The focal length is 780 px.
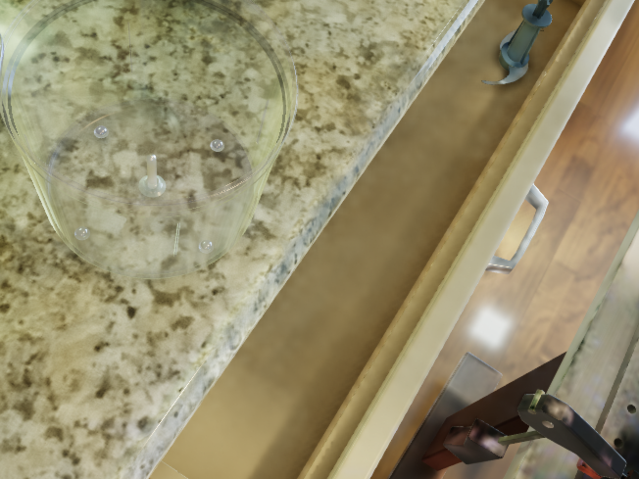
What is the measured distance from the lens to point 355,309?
0.59m

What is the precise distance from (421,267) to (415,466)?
711 millimetres

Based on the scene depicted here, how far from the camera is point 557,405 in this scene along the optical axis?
43.4 centimetres

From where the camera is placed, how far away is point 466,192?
652 mm

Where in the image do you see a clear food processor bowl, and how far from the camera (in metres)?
(138, 151), 0.451 metres

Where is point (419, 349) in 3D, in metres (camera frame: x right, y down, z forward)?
(0.062, 0.068, 0.479)

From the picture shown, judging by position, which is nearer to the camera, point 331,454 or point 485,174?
point 331,454

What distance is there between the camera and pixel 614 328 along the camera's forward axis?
53.7 cm

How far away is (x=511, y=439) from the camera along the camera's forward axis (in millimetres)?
497

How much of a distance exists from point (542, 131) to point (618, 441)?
0.738ft

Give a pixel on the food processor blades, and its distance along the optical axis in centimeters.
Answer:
[528,27], 68.2 centimeters

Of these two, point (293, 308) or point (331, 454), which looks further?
point (293, 308)

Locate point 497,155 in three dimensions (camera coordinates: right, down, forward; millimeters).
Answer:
(134, -64, 588)

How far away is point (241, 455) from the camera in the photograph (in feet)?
1.72

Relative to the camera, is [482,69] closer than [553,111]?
No

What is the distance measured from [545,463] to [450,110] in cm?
32.7

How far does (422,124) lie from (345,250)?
5.73 inches

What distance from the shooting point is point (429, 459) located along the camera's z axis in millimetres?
1219

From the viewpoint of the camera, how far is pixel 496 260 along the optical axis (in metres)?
0.59
